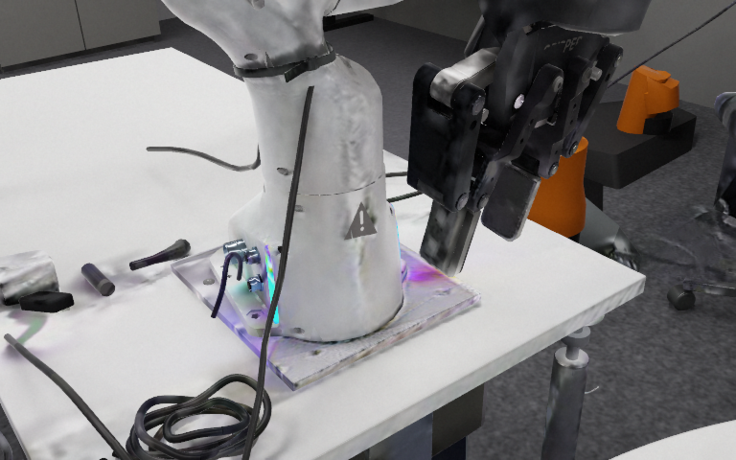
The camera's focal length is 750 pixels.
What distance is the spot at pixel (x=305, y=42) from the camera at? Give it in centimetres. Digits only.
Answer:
56.1
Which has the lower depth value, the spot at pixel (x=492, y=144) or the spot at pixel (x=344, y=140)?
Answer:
spot at pixel (x=492, y=144)
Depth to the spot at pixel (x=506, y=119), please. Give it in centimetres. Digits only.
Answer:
31.1
